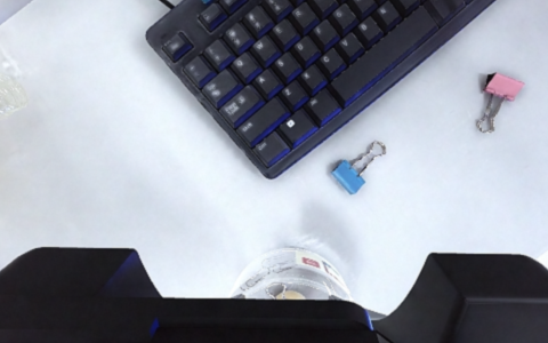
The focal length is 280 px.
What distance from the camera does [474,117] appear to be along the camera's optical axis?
0.755ft

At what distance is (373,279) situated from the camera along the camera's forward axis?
23.5 centimetres

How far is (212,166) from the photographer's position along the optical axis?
0.244 m

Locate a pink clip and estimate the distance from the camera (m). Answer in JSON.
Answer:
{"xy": [505, 88], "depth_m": 0.222}

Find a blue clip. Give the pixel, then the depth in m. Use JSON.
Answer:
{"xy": [345, 176], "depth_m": 0.228}

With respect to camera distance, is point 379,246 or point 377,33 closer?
point 377,33

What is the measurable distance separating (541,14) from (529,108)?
82 millimetres

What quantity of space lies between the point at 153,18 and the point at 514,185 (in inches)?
13.32

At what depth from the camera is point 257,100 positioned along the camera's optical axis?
21.4 centimetres

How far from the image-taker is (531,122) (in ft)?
0.745

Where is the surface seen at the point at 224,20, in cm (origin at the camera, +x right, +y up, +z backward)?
(-3.6, 11.2, -21.3)

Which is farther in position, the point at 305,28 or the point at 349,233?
the point at 349,233

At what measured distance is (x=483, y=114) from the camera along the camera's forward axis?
0.230m

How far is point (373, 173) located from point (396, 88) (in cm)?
7.5

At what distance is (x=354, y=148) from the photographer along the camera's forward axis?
237 millimetres

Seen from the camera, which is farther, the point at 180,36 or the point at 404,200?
the point at 404,200

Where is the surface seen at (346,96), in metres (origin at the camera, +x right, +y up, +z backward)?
(0.057, 0.057, -0.214)

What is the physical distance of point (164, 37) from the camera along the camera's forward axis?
0.703ft

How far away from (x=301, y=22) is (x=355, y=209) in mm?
154
